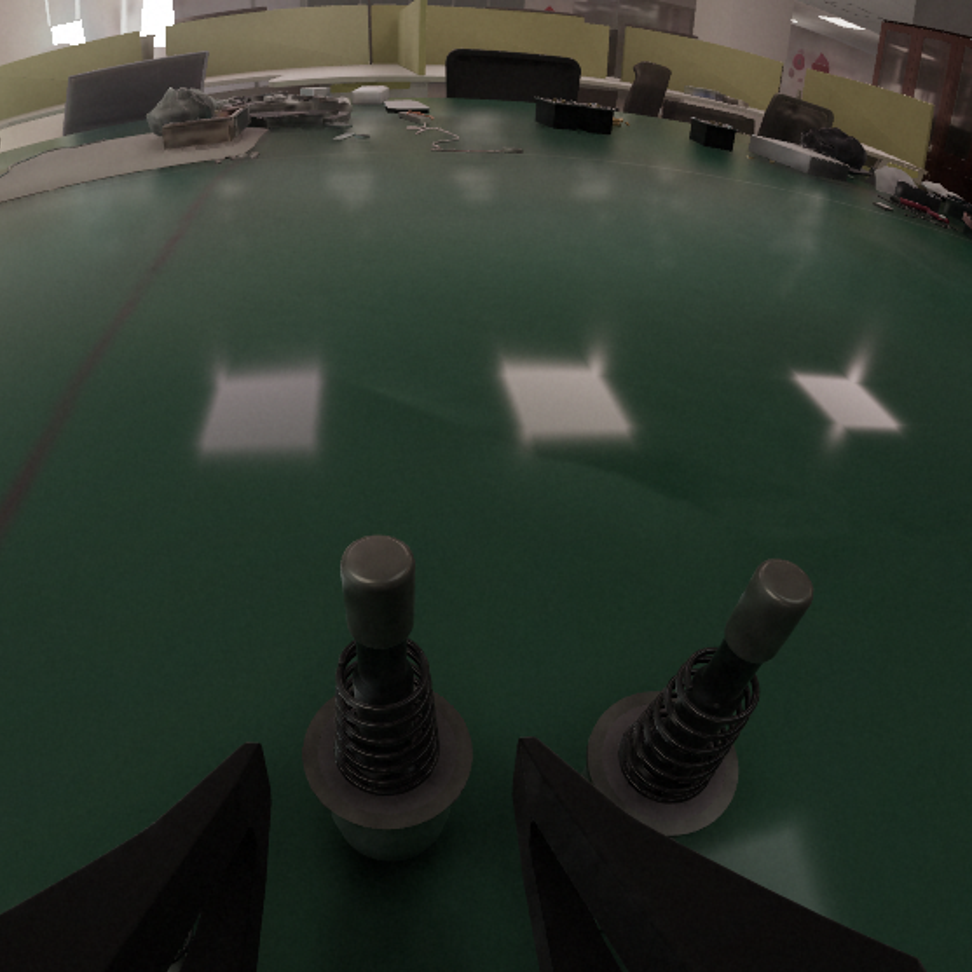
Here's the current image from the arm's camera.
distance gripper fingertips→the point at 412,486?
[a] 5.9 cm
[b] 12.2 cm
Answer: [b]
to get to the point at 166,341, which way does the gripper go and how far on each axis
[a] right 11.2 cm; up 5.3 cm; forward 23.0 cm
[b] left 11.2 cm; up 5.3 cm; forward 23.0 cm
[c] left 11.2 cm; down 5.3 cm; forward 23.0 cm
[d] right 11.2 cm; down 5.3 cm; forward 23.0 cm
Answer: [b]
how much to move the arm left or right and up or down so it lines up with the point at 761,468
[a] right 14.8 cm; up 1.3 cm
[b] left 14.8 cm; up 1.3 cm
Answer: [a]
